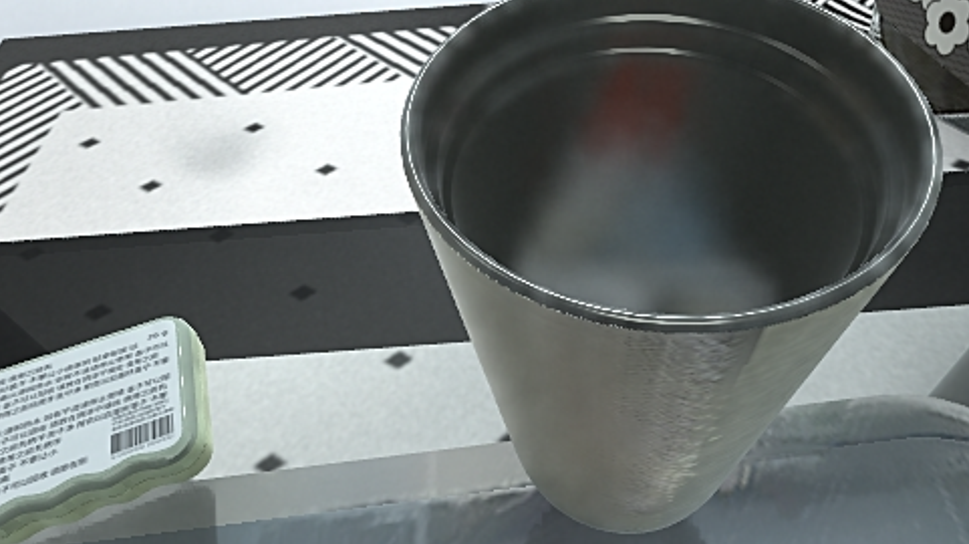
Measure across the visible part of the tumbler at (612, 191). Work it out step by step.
Actual span ≈ 8.5 cm
Endpoints: (435, 48), (821, 359)
Span in the image = √((821 - 435)² + (359 - 48)²) = 496 px
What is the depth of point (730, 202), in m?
0.168
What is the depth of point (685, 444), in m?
0.124
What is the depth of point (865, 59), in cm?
12.4
